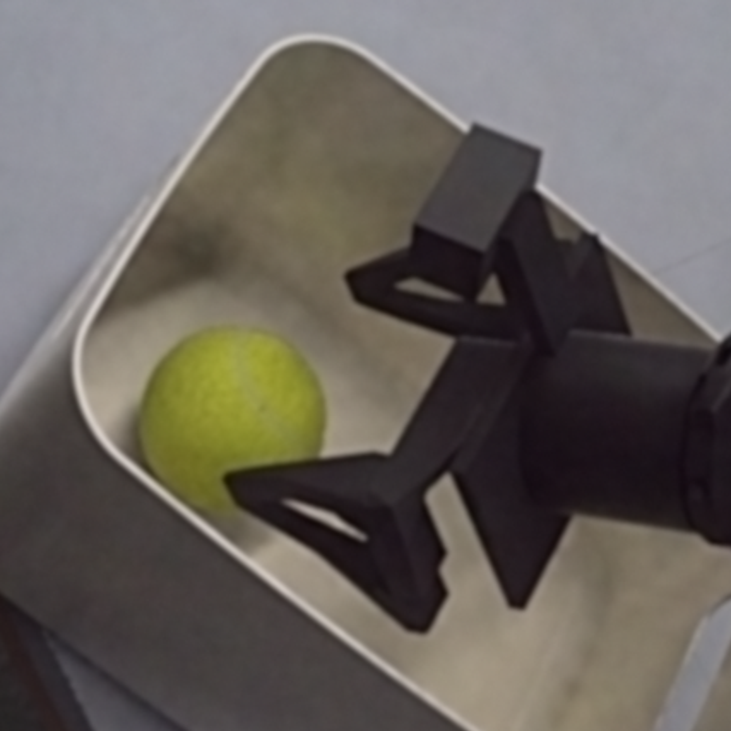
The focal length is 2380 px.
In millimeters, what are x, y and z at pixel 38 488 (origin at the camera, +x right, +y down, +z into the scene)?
(-101, 38, 739)

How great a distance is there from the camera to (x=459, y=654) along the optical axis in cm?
89.8

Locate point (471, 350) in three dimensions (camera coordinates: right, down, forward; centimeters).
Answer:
(3.3, -0.5, 73.1)

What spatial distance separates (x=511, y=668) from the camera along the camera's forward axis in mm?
907

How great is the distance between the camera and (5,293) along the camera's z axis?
0.865 meters

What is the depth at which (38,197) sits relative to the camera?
34.85 inches

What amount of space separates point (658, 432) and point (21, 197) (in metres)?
0.293

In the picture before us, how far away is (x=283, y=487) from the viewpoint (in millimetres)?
741

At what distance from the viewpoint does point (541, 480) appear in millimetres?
721

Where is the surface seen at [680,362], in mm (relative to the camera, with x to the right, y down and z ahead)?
(93, -1, 705)

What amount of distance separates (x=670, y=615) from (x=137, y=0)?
314mm

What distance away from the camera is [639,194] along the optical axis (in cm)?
103.1

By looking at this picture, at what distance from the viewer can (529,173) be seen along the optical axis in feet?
2.233

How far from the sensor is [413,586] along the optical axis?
0.723 metres
